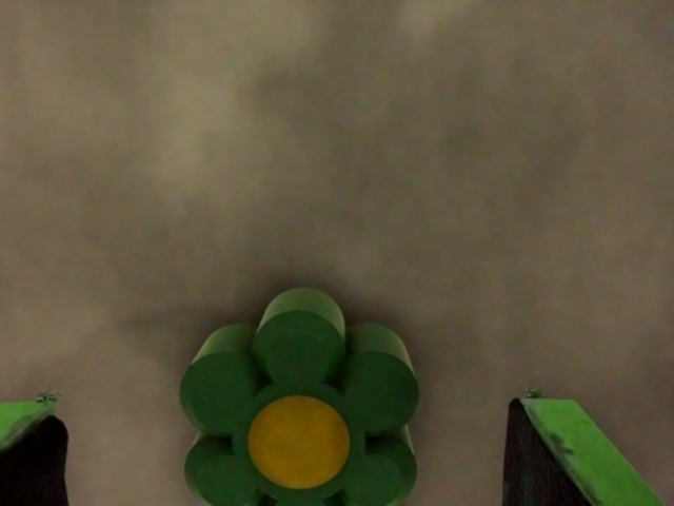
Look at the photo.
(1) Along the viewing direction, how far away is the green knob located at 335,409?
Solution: In this image, the depth of the green knob located at 335,409 is roughly 8.2 centimetres.
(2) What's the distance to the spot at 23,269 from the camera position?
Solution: The estimated depth of the spot at 23,269 from the camera is 11.1 centimetres.
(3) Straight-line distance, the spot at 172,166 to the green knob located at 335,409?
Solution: A straight line from the spot at 172,166 to the green knob located at 335,409 would be 5.6 centimetres long.
